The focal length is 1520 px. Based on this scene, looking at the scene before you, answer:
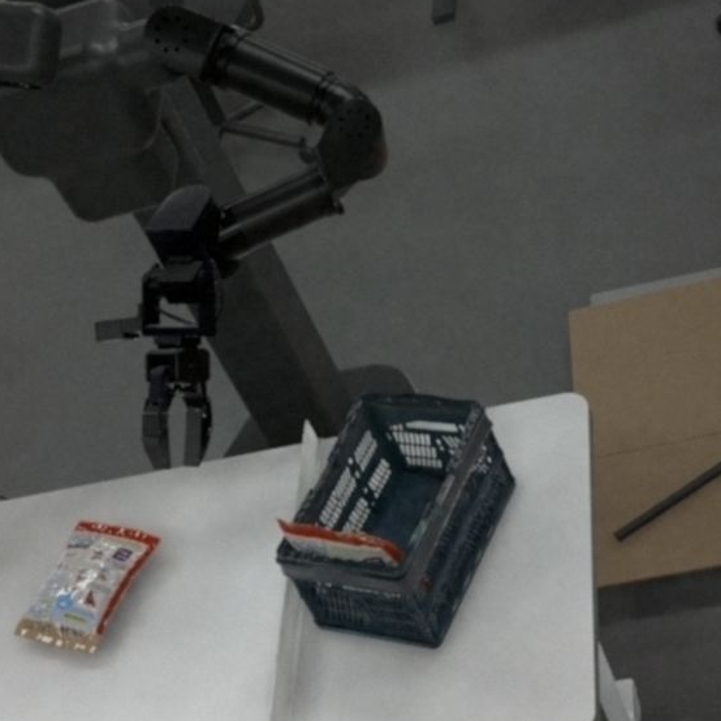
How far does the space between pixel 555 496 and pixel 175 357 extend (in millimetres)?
568

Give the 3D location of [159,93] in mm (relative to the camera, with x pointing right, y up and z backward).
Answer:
(-308, 410, -2342)

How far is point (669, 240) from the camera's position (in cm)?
364.9

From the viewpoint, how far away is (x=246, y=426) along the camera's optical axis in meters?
3.255

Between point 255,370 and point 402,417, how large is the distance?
29.82 inches

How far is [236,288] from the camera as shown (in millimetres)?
2743

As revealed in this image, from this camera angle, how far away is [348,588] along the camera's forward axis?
2071 mm

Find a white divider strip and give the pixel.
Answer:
[280, 698]

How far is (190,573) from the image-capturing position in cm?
229.6

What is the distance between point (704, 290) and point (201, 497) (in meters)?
1.414

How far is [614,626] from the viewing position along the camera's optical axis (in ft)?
9.474

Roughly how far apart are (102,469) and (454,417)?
1.846m

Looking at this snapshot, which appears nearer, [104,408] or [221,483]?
[221,483]

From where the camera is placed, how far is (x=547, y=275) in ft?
12.196

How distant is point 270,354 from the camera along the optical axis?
285.6 centimetres

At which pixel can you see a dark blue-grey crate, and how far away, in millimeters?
[463, 518], 2069 millimeters

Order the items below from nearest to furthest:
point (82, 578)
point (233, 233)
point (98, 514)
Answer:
1. point (233, 233)
2. point (82, 578)
3. point (98, 514)

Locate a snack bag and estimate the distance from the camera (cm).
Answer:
(332, 544), 196.5 cm

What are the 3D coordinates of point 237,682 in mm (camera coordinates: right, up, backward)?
(-170, -446, -2106)

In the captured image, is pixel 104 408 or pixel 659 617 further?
pixel 104 408
